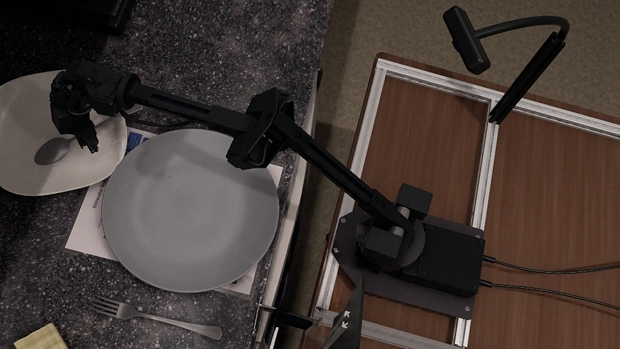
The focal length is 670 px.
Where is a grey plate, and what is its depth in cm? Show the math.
Position in the image: (148, 203)
Edges: (124, 155), (253, 267)
Size in the image = √((253 − 124)² + (267 − 155)²) = 171 px
Actual size ≈ 26.5 cm
Distance from the camera = focal length × actual size ÷ size in the image = 670 × 26.5 ÷ 171 = 103.8 cm
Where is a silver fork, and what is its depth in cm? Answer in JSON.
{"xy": [126, 312], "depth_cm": 95.4}
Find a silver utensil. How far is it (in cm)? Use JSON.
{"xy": [48, 156], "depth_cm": 102.0}
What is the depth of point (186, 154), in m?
1.06
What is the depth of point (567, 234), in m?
1.12
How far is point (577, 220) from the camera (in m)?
1.14
